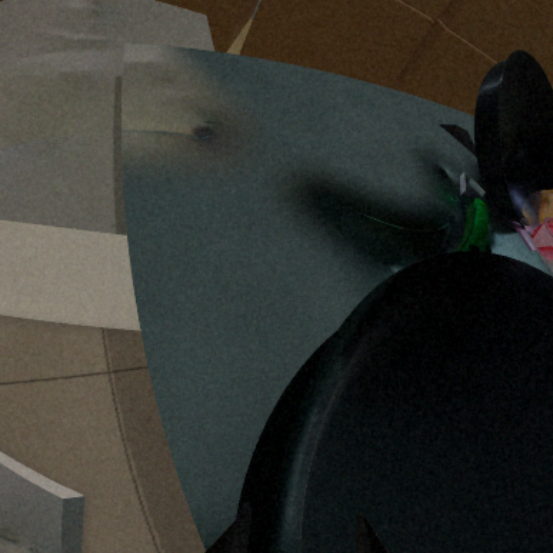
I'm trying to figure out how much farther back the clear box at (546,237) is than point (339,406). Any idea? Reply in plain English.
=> In this image, the clear box at (546,237) is behind point (339,406) by roughly 13.2 inches.
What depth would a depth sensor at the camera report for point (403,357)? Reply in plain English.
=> Along the camera's viewing axis, point (403,357) is 8.5 inches out.
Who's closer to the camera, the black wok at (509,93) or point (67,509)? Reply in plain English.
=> Of the black wok at (509,93) and point (67,509), the shallower in depth is point (67,509).
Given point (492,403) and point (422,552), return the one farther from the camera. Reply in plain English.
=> Out of point (492,403) and point (422,552), the one further from the camera is point (492,403).
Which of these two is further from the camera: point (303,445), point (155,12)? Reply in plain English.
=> Between point (303,445) and point (155,12), the object deeper in the scene is point (155,12).
